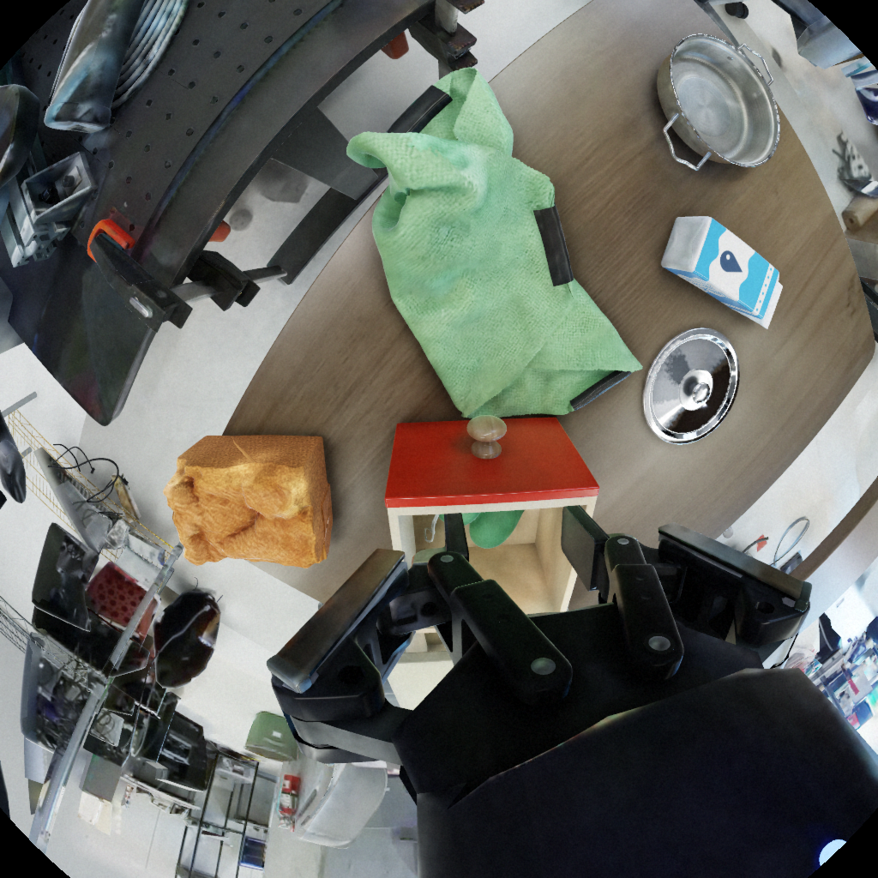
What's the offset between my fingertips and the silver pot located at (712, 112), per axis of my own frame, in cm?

16.3 centimeters to the right / 26.5 centimeters up / 4.9 centimeters forward

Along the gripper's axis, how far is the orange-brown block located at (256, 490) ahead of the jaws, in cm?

6.8 centimeters

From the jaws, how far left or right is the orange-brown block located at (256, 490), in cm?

14.7 centimeters to the left

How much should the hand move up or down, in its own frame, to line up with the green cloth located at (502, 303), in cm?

10.6 centimeters up

